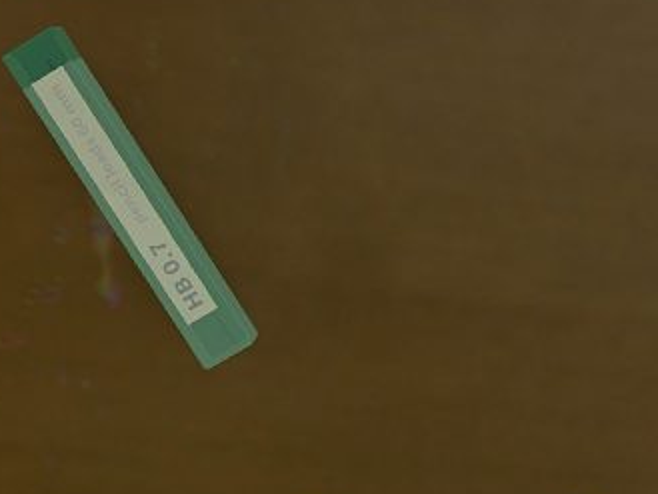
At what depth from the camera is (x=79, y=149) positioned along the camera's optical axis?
217 millimetres

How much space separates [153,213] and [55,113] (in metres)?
0.02

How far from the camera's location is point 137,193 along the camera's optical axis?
218mm

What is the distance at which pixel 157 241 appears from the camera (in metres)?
0.22

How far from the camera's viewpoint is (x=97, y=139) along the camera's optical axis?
217mm

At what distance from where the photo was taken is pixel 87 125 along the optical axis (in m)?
0.22

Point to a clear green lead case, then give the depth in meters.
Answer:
[193, 295], 0.220 meters

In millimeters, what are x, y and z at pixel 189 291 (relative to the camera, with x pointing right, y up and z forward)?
(-25, -8, 220)

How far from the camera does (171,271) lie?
0.22 metres

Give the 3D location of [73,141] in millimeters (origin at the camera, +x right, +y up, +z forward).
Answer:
(-45, 19, 217)

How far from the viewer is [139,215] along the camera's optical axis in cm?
21.9

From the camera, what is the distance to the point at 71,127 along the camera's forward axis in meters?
0.22
